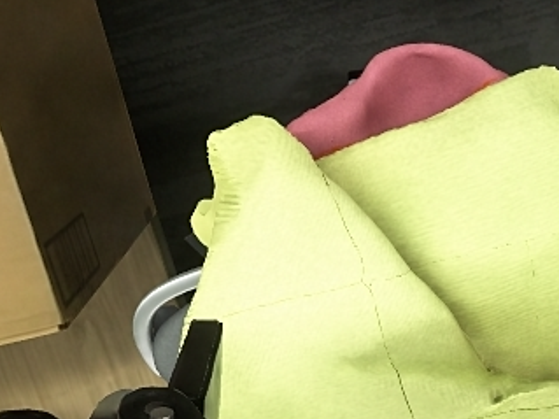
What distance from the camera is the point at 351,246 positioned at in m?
0.228

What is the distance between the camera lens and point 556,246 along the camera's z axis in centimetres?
24.6

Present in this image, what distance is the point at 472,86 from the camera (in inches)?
10.35

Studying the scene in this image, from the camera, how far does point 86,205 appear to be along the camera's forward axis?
1.534ft

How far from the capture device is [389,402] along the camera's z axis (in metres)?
0.229

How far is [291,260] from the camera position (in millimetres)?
226

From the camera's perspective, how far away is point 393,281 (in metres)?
0.233

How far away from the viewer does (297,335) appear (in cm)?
23.7

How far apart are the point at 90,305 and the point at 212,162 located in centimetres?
46.3

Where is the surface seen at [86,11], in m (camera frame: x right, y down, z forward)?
(-0.148, -0.152, 0.571)

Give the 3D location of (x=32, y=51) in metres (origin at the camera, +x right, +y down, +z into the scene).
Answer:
(-0.146, -0.092, 0.436)

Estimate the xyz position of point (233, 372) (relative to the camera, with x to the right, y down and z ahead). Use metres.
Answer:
(-0.015, 0.053, 0.237)

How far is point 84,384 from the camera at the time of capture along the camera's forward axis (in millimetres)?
683
